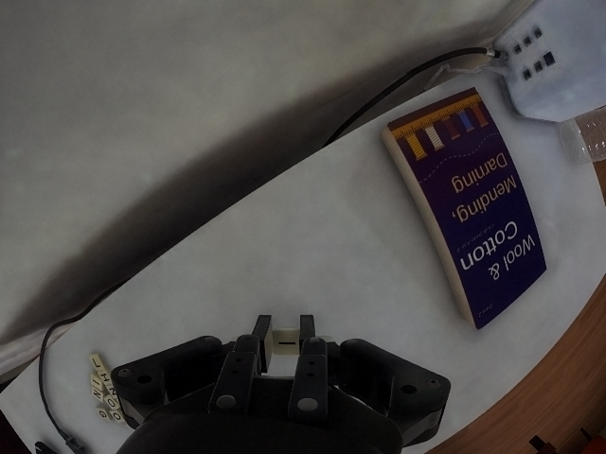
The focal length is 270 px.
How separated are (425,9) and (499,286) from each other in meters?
0.239

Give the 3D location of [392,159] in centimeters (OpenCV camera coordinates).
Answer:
(7.6, -5.7, 21.4)

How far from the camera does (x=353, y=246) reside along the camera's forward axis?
21.5cm

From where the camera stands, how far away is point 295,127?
0.297 metres

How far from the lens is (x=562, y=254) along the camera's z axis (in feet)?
0.710

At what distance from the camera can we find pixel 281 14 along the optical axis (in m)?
0.110

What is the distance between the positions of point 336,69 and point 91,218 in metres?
0.258

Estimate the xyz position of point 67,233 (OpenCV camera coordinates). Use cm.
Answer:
(-21.7, 0.6, 18.2)

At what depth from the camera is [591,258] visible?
0.217 meters

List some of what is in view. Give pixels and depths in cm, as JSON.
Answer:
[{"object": "black power cable", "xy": [96, 303], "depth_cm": 25.8}, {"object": "purple paperback book", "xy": [482, 237], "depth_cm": 18.6}]

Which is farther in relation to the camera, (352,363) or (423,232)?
(423,232)

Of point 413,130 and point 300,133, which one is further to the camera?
point 300,133

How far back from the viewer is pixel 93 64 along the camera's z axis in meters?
0.073

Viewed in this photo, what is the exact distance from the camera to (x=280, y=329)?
168 millimetres

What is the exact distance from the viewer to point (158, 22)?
0.076m

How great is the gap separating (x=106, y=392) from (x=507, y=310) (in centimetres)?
46.1

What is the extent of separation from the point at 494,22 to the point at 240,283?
16.45 inches

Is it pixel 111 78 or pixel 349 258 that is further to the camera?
pixel 349 258
